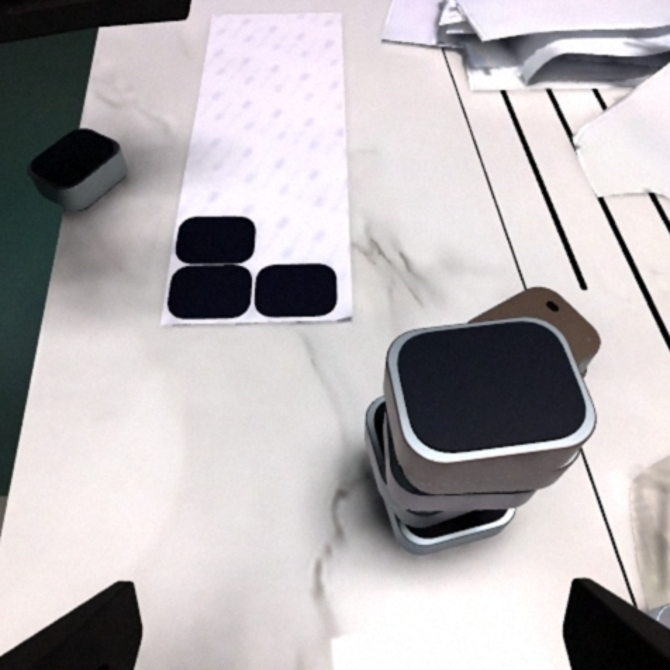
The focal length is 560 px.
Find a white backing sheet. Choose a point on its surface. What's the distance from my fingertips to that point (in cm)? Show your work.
Where the fingertips would meet: at (347, 605), depth ~ 10.9 cm
White backing sheet: at (299, 130), depth ~ 42.9 cm
Forward = object depth - fingertip depth = 42.9 - 10.9 = 32.0 cm
Right of the fingertips ~ -3.1 cm
Down from the fingertips ~ -24.5 cm
Distance = sqrt(forward**2 + right**2 + down**2) = sqrt(32.0**2 + (-3.1)**2 + (-24.5)**2) = 40.4 cm
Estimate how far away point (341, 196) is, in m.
0.393
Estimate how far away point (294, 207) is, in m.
0.388
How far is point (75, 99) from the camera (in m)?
1.673
